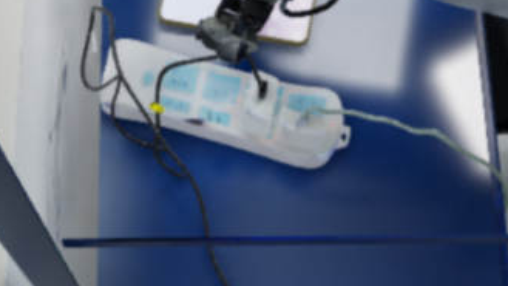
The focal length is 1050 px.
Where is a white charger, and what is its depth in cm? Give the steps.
Pixel: (295, 132)
Edge pixels: (279, 125), (324, 135)
Size in the image = sqrt((324 - 279)**2 + (135 - 125)**2) = 46 px
Real size ~ 4.2 cm
Distance from the camera = focal length * real size / size in the image = 1050 * 4.2 / 46 = 95.9 cm
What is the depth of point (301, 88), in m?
1.041
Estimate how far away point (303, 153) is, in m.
1.014
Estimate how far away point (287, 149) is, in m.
1.017
